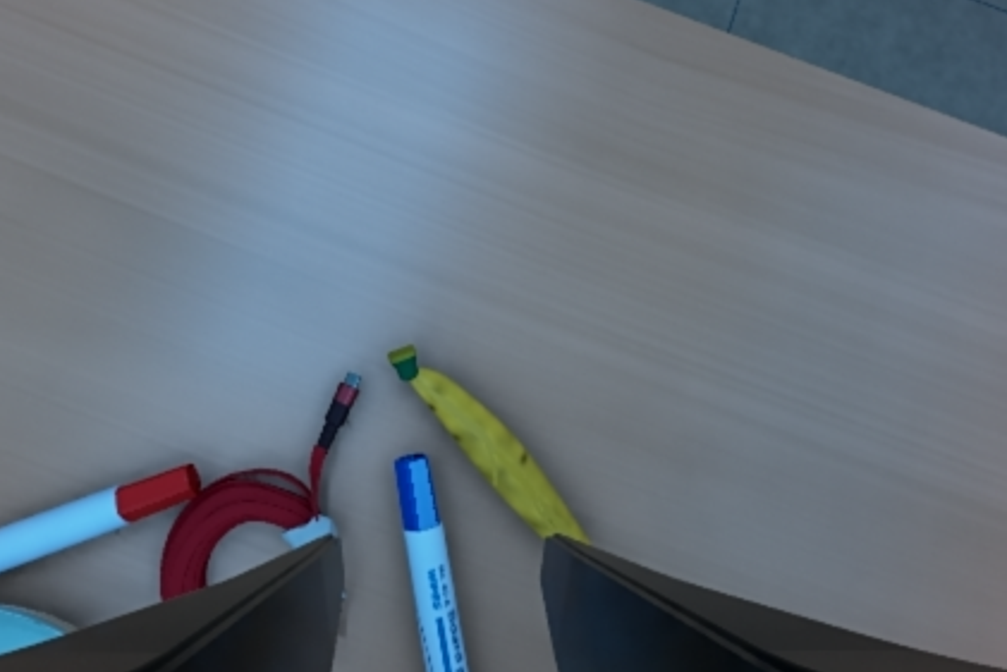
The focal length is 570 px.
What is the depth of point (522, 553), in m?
0.275
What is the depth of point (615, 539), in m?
0.278
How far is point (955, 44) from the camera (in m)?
1.136
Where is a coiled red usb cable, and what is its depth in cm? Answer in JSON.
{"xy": [197, 536], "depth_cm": 25.8}
